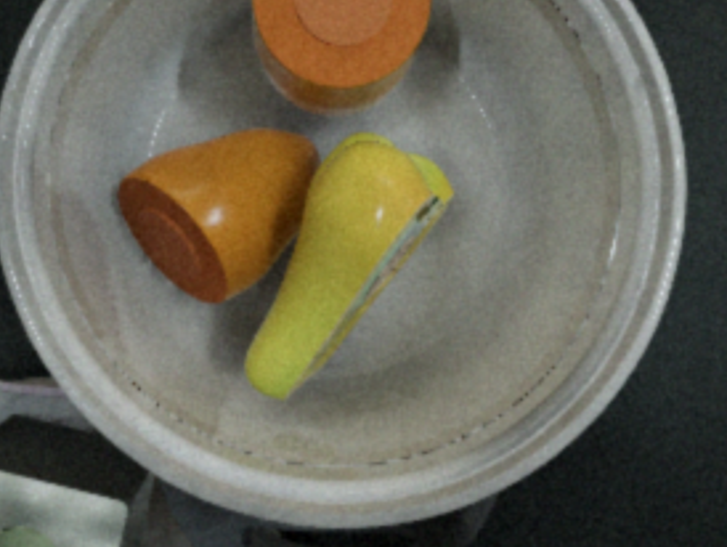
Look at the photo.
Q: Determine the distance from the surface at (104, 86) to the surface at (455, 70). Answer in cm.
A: Approximately 9.0 cm
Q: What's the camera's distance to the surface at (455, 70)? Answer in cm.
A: Approximately 14.7 cm
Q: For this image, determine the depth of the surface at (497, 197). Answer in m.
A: Approximately 0.151 m
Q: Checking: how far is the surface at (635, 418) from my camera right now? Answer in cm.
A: Approximately 16.0 cm
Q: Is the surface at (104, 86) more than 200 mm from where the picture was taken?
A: No
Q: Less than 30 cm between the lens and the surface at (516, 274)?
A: Yes
